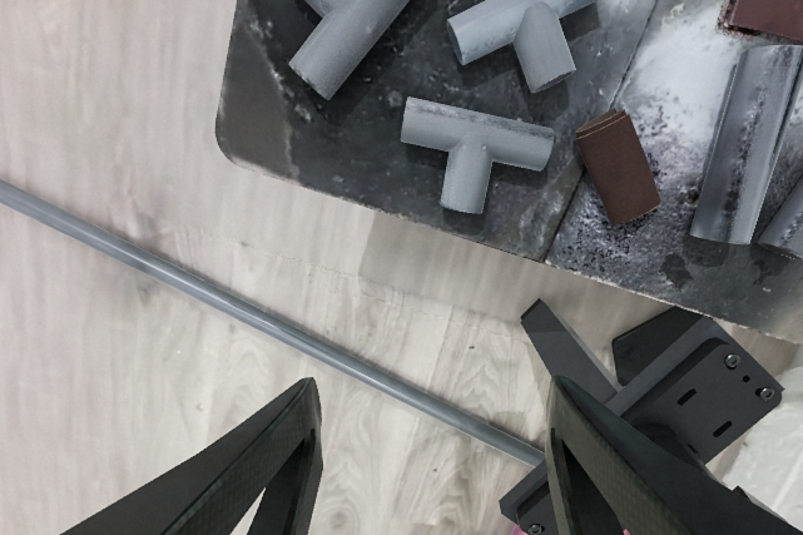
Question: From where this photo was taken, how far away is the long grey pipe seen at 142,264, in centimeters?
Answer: approx. 48.6 cm

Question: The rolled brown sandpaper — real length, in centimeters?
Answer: approx. 6.6 cm

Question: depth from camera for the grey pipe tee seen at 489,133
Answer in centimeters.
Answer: approx. 22.1 cm

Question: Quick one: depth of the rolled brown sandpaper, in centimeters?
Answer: approx. 23.0 cm

